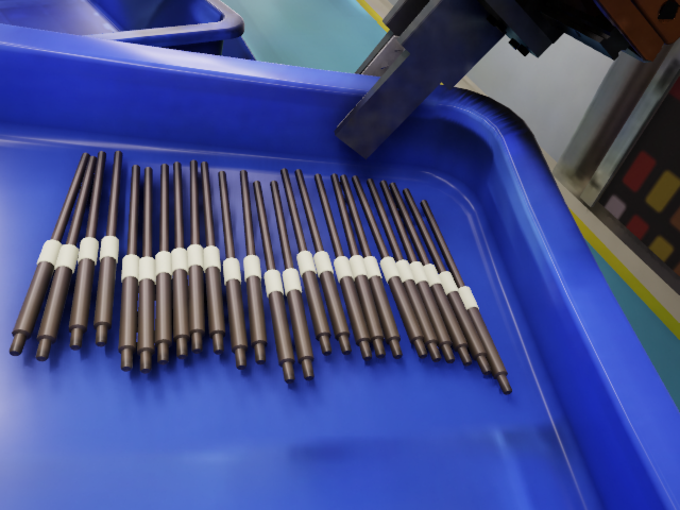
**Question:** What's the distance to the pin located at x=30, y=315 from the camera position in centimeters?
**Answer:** 15.4cm.

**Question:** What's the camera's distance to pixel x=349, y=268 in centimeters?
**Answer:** 19.1cm.

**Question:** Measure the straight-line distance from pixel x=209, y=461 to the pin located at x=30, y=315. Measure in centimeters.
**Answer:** 6.3cm.

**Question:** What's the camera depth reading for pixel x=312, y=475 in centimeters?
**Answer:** 14.5cm.

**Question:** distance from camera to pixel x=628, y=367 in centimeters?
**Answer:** 13.8cm.

